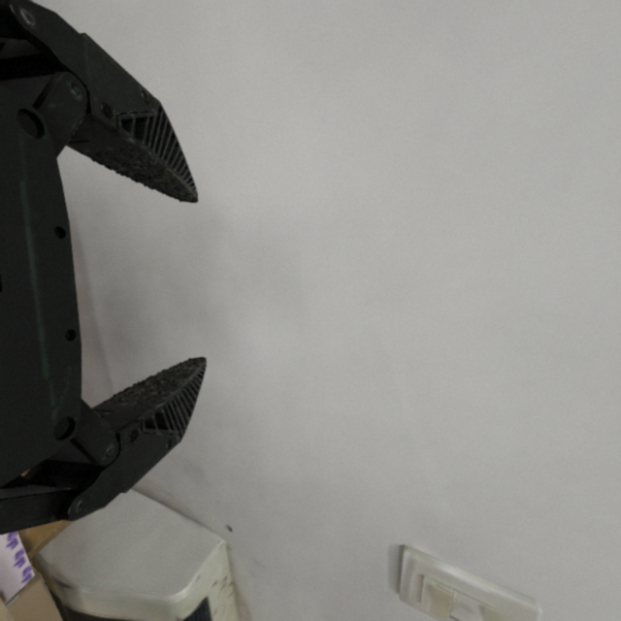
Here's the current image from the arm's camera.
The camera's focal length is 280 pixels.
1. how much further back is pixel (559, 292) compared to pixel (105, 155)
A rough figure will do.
8 centimetres.
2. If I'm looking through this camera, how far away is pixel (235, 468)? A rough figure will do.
40 centimetres.
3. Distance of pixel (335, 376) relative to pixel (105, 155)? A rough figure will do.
25 centimetres.
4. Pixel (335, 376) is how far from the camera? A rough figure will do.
29 centimetres.
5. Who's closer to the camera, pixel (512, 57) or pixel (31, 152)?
Pixel (31, 152).
